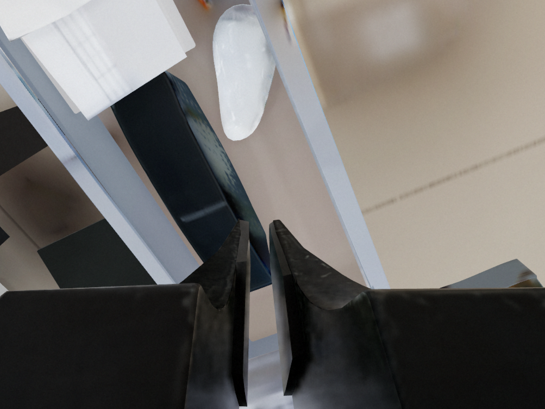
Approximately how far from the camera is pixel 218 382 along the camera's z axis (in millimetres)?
50

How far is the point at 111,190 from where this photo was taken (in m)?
0.17

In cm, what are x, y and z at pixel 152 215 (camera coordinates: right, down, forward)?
(-7.4, 0.7, 20.4)

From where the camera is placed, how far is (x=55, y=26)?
0.13 m

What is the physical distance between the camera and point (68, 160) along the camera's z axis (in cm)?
15.8

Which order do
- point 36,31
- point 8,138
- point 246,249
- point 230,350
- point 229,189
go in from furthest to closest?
point 8,138 > point 229,189 > point 36,31 > point 246,249 > point 230,350

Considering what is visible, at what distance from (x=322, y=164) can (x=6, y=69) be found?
14.8 centimetres

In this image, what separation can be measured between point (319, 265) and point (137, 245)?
5.01 inches

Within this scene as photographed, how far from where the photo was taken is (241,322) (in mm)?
83

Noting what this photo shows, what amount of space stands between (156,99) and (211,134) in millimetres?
35

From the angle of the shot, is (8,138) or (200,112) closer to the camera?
(200,112)

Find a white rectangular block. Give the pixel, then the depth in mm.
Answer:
[183,34], 153 mm

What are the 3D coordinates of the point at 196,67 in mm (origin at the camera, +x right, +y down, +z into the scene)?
(-41, -74, 181)

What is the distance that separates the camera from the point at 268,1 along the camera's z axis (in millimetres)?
136

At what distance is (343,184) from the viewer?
0.581 feet

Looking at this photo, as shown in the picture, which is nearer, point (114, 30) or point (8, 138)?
point (114, 30)

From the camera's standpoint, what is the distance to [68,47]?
0.14 meters

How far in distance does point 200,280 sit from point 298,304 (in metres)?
0.02
